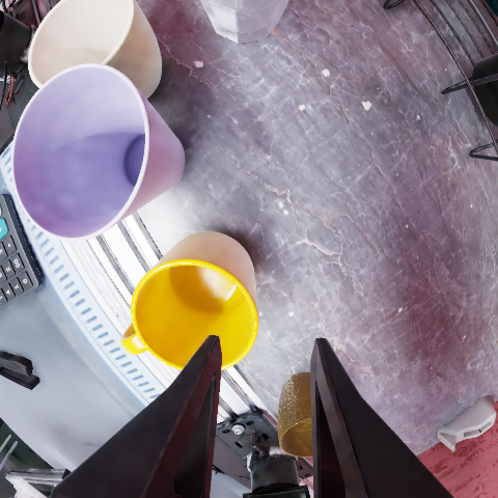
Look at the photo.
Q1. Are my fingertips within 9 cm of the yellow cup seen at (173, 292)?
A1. Nope.

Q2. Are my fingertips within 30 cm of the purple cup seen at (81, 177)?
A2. Yep.

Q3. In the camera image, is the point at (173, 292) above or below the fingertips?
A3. Above.

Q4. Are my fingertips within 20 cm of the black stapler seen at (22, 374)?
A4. Nope.

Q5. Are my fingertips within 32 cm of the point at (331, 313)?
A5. Yep.

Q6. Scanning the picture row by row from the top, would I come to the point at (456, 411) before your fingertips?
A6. Nope.

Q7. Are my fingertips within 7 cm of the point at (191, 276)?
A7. Nope.

